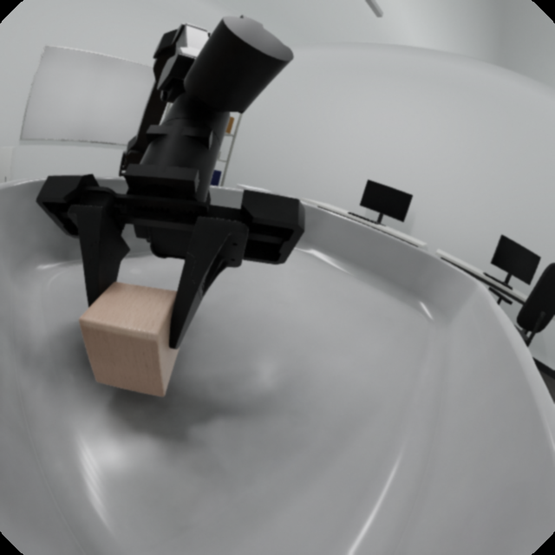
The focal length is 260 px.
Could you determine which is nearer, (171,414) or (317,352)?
(171,414)

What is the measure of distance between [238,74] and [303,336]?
0.237 metres

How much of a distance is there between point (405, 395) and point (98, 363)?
0.805 ft

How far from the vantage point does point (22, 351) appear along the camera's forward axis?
0.361 feet

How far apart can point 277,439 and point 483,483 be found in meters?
0.120

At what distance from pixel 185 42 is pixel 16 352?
0.357m

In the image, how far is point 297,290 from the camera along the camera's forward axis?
1.195ft

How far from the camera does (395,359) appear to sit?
0.261m

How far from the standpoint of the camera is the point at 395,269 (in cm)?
48.0

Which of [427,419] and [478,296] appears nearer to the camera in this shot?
[427,419]

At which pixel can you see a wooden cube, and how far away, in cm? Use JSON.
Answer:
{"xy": [127, 338], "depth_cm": 10.7}

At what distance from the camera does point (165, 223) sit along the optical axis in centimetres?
15.8

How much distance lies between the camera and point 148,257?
32.9 centimetres

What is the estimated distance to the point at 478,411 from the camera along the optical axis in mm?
112

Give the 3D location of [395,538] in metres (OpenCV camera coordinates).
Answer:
(0.058, 0.130, 0.072)

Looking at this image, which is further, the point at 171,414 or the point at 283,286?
the point at 283,286

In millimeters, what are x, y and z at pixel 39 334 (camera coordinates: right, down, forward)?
(-187, 45, 140)

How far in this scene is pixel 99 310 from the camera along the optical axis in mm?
111
